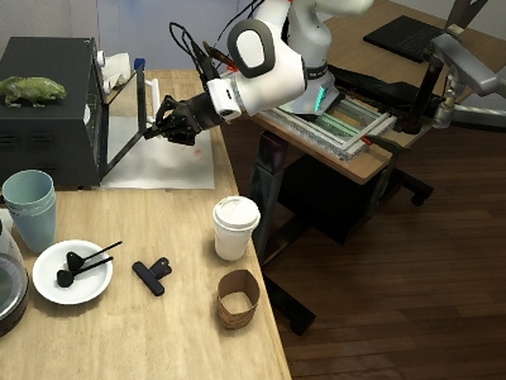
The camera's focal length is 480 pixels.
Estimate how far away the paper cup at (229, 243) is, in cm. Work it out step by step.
Real size ≈ 6.2 cm
Endpoints: (215, 241), (246, 246)
Apparent size = sqrt((246 - 215)^2 + (246 - 241)^2) = 31 px
Distance from the camera = focal length * real size / apparent size = 480 * 6.2 / 31 = 96.0 cm
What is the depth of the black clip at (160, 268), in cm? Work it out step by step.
Real size ≈ 6.1 cm
Endpoints: (144, 282), (169, 261)
Apparent size = sqrt((169 - 144)^2 + (282 - 261)^2) = 33 px
Distance from the camera = focal length * real size / apparent size = 480 * 6.1 / 33 = 88.7 cm
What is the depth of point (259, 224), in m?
1.683
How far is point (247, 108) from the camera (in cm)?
94.0
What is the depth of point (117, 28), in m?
2.450
